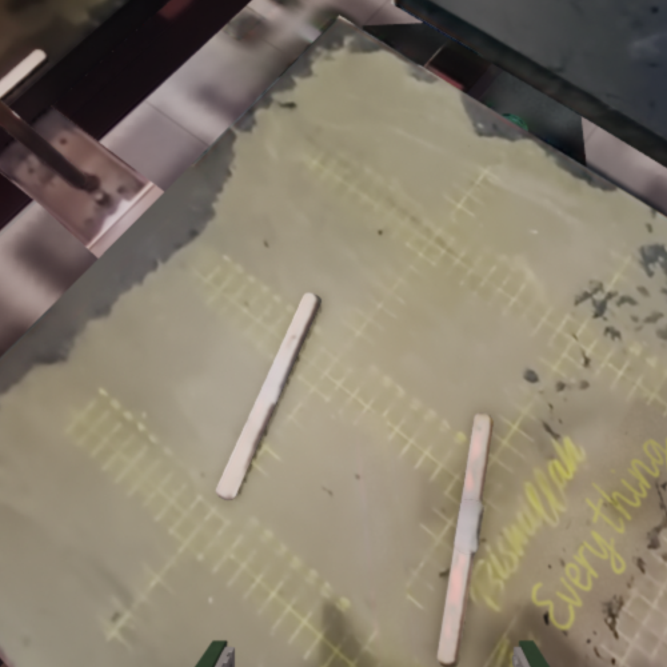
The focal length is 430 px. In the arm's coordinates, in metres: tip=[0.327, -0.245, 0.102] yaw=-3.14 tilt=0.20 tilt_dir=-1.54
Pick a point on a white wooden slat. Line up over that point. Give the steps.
White wooden slat: at (295, 330)
Where the gripper would land: (376, 579)
Error right in the picture ≈ -0.048 m
Error up in the picture ≈ 0.132 m
Picture right, in the arm's axes = (cos(yaw), sin(yaw)) = (cos(-3.14), sin(-3.14)) = (-1.000, -0.002)
Picture up, in the arm's axes = (-sin(yaw), cos(yaw)) = (0.002, -1.000)
Move = error right * picture right + error up * picture up = -0.048 * (-1.000, -0.002) + 0.132 * (0.002, -1.000) = (0.048, -0.132) m
New position = tip + move = (0.327, -0.245) + (0.048, -0.132) = (0.375, -0.377) m
Distance to move = sqrt(0.048^2 + (-0.132)^2) = 0.140 m
Lined up already (within 0.02 m)? 0.140 >= 0.02, so no
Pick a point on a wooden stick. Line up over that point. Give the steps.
Wooden stick: at (446, 656)
Where the gripper would land: (376, 579)
Error right in the picture ≈ 0.035 m
Error up in the picture ≈ -0.033 m
Picture right, in the arm's axes = (cos(yaw), sin(yaw)) = (cos(-3.14), sin(-3.14)) = (-1.000, -0.002)
Picture up, in the arm's axes = (-sin(yaw), cos(yaw)) = (0.002, -1.000)
Move = error right * picture right + error up * picture up = 0.035 * (-1.000, -0.002) + (-0.033) * (0.002, -1.000) = (-0.035, 0.033) m
New position = tip + move = (0.327, -0.245) + (-0.035, 0.033) = (0.292, -0.212) m
Distance to move = sqrt((-0.035)^2 + 0.033^2) = 0.048 m
Lined up already (within 0.02 m)? 0.048 >= 0.02, so no
